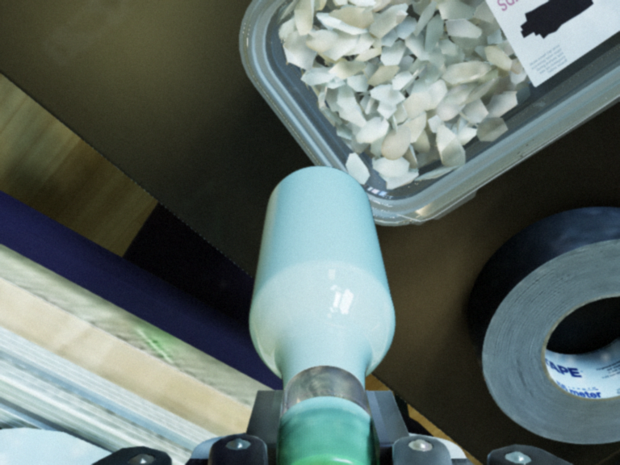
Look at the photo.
how far away is point column 580, row 231 from the green capped bottle at pixel column 320, row 234
I need it in mm. Number only.

227

When you look at this photo, can you tell me which of the two, the green capped bottle at pixel column 320, row 234 or point column 580, row 231, is positioned farther away from the camera that took it?

point column 580, row 231

What's the distance from my viewpoint to point column 551, row 459 in mm? Number only.

122

